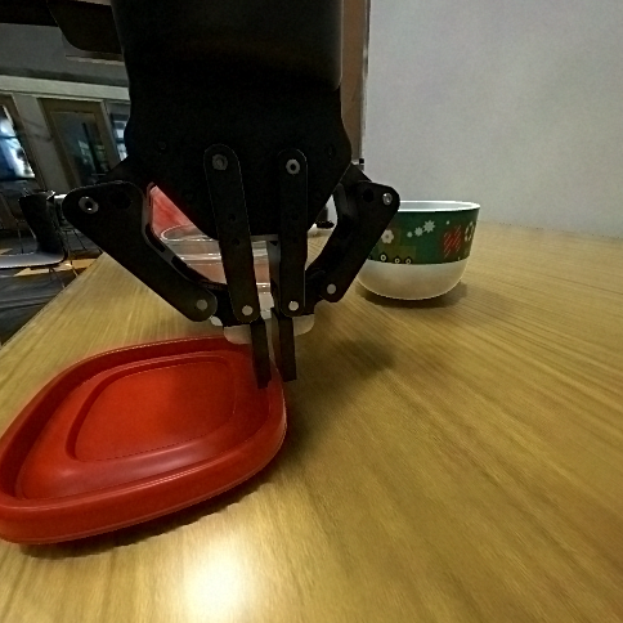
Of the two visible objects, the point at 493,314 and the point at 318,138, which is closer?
the point at 318,138

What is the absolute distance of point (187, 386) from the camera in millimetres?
159

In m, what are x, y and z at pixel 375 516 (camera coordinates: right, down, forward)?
(0.024, 0.077, 0.103)

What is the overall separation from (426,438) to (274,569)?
0.08 meters

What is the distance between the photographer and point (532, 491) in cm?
10.7

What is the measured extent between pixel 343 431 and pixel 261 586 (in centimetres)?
6.8

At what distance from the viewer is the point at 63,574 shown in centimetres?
9.6

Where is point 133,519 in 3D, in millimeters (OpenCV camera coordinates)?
(-58, 69, 98)

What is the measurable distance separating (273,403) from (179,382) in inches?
2.37

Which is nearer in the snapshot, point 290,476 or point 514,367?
point 290,476

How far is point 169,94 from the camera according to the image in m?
0.10

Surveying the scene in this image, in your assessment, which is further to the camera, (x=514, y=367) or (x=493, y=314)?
(x=493, y=314)

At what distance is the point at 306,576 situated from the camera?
0.09m

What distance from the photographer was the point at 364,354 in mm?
206

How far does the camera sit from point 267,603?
0.08 m

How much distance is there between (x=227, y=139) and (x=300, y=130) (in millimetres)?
28

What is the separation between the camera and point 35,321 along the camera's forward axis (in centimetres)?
29.0
